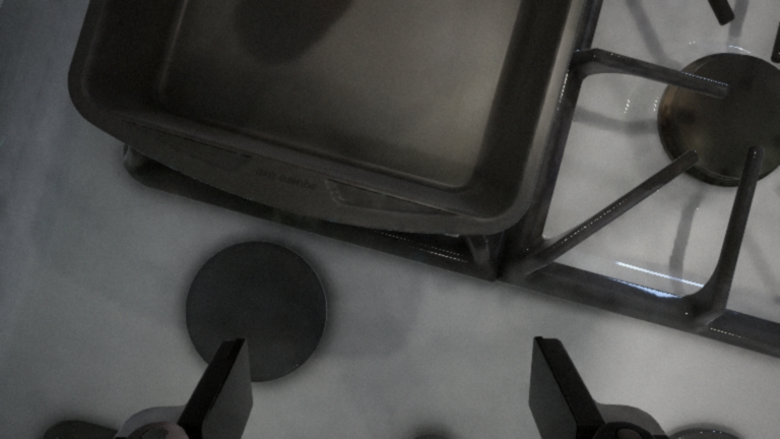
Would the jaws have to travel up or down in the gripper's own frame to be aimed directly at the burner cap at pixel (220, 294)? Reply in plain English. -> In the gripper's own frame, pointing straight at the burner cap at pixel (220, 294) requires the gripper to move down.
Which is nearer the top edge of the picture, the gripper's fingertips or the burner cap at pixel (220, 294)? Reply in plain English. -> The burner cap at pixel (220, 294) is closer to the top edge than the gripper's fingertips.
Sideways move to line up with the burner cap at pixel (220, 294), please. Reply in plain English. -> 9.6 cm left to line up with the burner cap at pixel (220, 294).
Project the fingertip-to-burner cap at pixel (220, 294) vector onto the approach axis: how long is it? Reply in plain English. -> 15.3 cm more.
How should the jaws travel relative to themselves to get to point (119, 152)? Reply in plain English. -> Looks like 15.8 cm left, 2.1 cm up and 18.7 cm forward.
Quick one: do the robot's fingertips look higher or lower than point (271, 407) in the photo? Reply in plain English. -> The robot's fingertips are higher in the photo.
